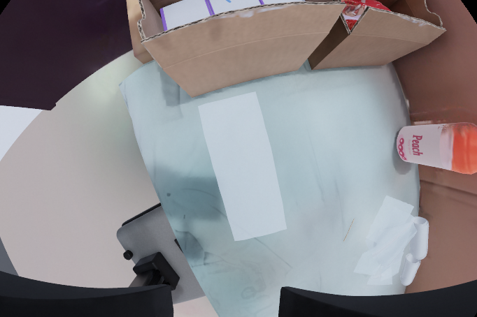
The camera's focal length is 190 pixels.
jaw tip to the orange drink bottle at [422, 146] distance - 412 mm
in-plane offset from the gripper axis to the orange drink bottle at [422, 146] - Right by 357 mm, then up by 110 mm
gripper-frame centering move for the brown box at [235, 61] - Right by 3 mm, then up by 200 mm
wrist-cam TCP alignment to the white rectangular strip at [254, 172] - Right by 36 mm, then up by 73 mm
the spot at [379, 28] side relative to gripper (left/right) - Right
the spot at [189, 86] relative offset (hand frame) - Left by 65 mm, then up by 191 mm, then forward by 184 mm
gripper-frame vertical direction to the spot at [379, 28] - Up
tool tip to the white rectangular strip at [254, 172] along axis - 270 mm
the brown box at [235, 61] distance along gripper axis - 139 mm
